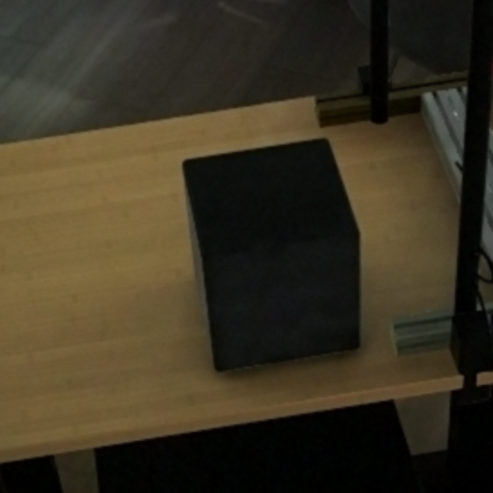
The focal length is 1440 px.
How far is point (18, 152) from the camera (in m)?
2.177
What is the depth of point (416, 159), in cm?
208.6
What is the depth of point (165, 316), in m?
1.899
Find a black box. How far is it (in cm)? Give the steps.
Pixel: (246, 204)
Edge pixels: (260, 148), (294, 359)
Span in pixels = sqrt((294 - 260)**2 + (359 - 148)**2) = 214 px
Real span ~ 26.9 cm
Distance = focal length * real span / span in pixels = 1440 * 26.9 / 214 = 181.0 cm
